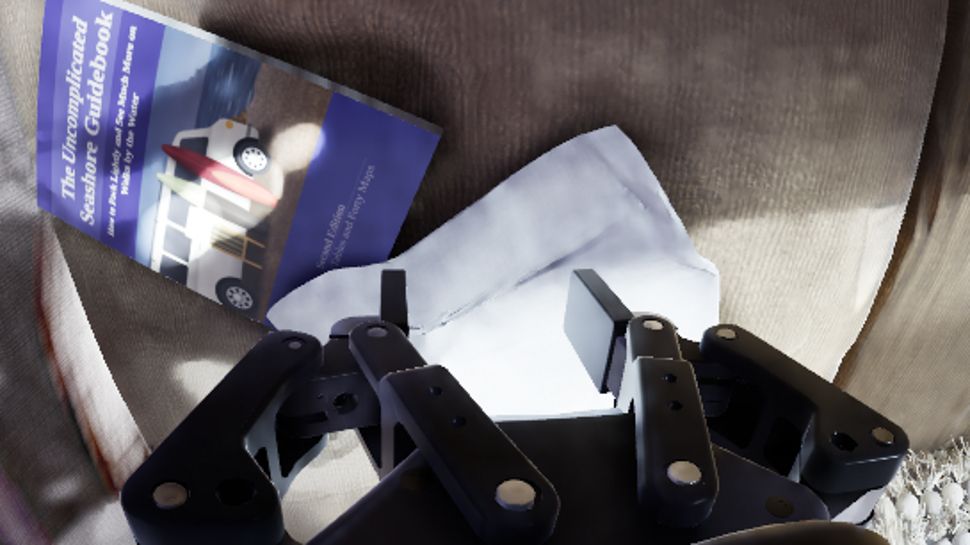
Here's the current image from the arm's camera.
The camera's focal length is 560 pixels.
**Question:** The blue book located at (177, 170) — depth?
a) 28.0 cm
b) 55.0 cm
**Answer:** a

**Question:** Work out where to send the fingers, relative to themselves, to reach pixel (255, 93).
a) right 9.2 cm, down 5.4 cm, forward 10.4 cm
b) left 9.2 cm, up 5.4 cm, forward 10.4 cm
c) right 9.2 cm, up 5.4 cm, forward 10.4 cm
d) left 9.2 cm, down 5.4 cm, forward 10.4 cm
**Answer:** b

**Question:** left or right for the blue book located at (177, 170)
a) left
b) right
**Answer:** a

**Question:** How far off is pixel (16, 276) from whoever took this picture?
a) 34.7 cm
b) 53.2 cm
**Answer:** a

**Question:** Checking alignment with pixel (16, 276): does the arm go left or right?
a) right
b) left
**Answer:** b

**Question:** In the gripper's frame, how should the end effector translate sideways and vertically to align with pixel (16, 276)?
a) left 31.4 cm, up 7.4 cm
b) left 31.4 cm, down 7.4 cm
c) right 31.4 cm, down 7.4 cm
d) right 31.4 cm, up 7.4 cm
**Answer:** b

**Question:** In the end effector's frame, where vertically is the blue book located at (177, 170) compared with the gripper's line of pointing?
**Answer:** up 1.4 cm

